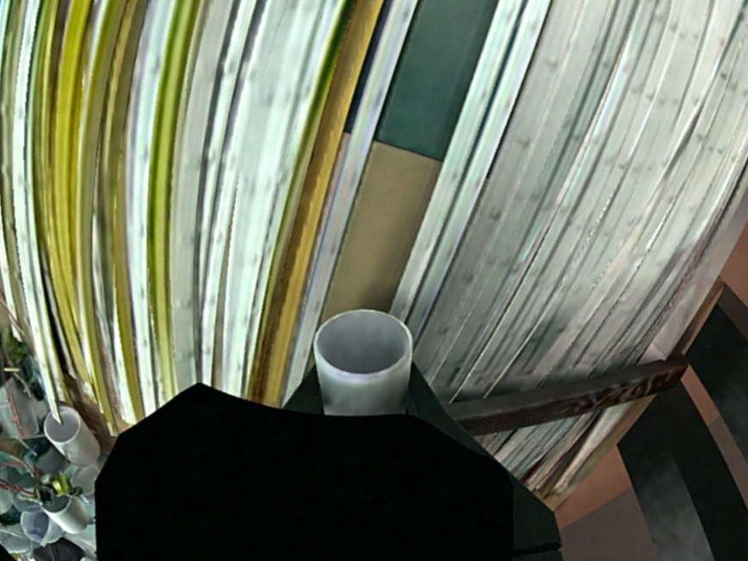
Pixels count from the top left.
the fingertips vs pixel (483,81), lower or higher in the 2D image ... lower
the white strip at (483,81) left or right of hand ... right
